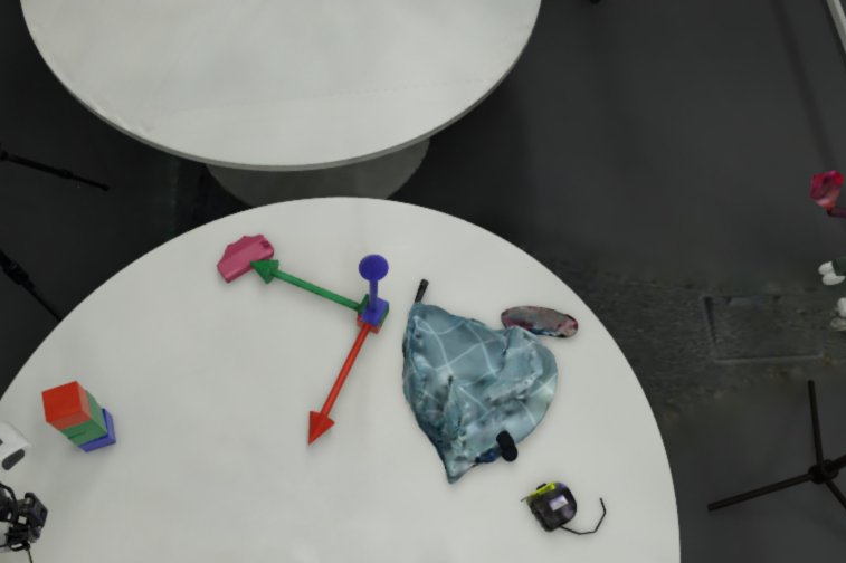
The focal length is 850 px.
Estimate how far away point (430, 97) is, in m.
1.868
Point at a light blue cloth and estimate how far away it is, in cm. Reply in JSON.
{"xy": [464, 417], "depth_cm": 147.1}
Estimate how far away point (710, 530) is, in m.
2.181
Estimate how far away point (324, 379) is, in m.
1.533
